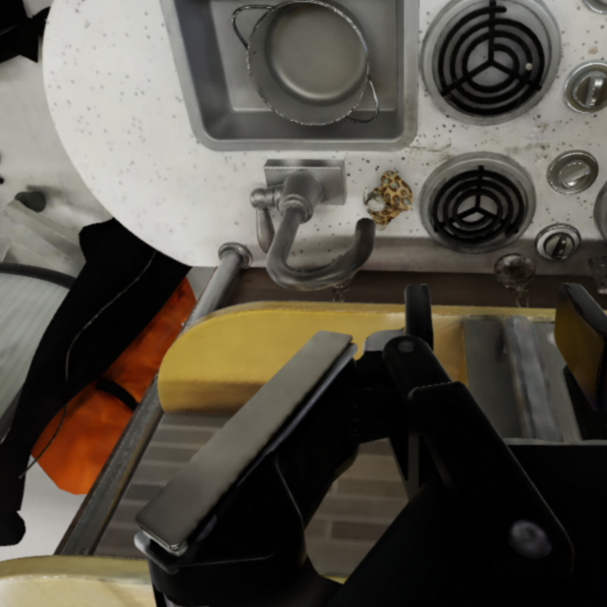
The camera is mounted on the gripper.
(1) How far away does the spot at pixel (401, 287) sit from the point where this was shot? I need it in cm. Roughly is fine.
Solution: Its depth is about 61 cm.
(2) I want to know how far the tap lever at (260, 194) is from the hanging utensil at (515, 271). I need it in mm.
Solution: Roughly 294 mm in a straight line.
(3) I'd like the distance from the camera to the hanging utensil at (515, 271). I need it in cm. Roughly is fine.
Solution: 52 cm.
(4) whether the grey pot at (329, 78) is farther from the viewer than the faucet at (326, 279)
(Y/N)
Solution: Y.
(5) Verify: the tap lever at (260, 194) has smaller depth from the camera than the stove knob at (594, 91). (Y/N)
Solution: N.
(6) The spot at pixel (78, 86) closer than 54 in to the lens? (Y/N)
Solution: Y.
